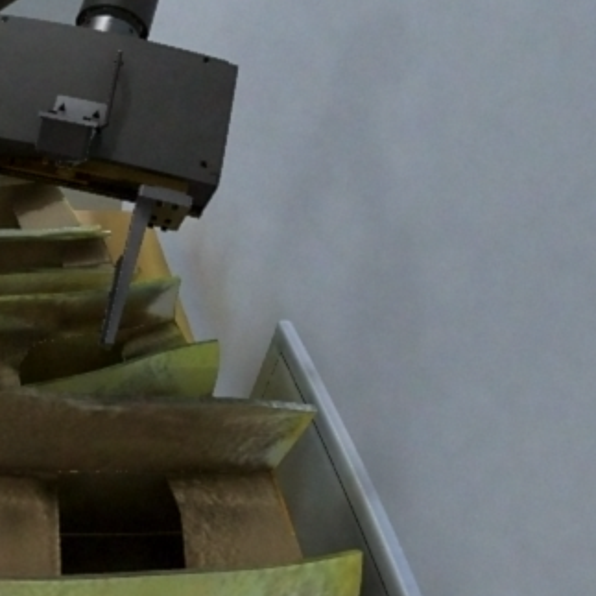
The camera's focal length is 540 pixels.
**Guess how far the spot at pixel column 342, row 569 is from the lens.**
~25.4 cm.

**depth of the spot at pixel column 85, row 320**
~41.6 cm.

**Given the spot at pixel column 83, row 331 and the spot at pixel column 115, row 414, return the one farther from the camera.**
The spot at pixel column 83, row 331.

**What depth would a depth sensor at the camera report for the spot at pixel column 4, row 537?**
~25.2 cm.

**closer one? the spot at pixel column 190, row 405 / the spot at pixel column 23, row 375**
The spot at pixel column 190, row 405.

